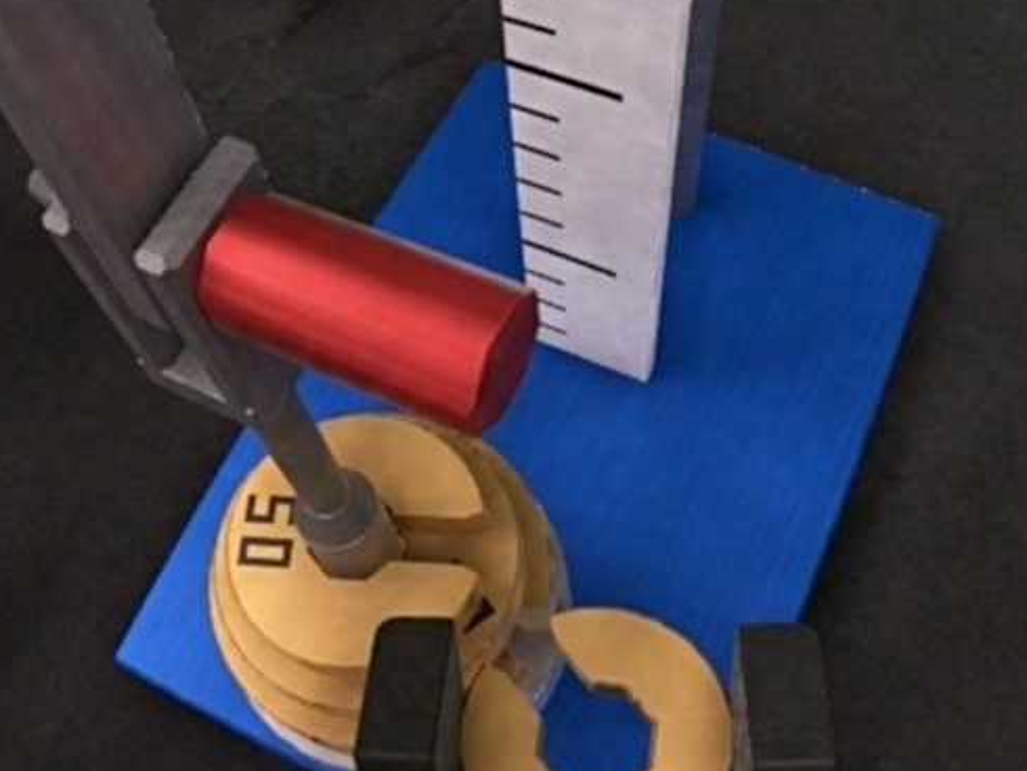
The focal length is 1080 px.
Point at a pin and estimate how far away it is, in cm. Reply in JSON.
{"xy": [382, 342], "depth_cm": 6.8}
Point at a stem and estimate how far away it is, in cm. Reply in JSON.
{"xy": [348, 549], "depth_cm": 12.7}
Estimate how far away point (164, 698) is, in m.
0.22
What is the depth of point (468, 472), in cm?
14.2
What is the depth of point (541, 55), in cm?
15.8
